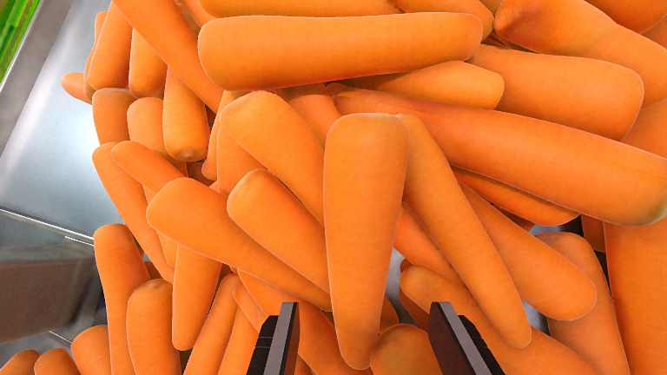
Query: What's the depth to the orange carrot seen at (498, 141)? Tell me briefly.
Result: Roughly 145 mm.
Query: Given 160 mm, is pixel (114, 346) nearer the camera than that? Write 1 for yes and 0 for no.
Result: 0
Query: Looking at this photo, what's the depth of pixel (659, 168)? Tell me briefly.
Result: 123 mm.
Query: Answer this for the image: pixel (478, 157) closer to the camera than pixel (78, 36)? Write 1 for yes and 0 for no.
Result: 1
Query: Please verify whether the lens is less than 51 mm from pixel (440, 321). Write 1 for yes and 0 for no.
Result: 0
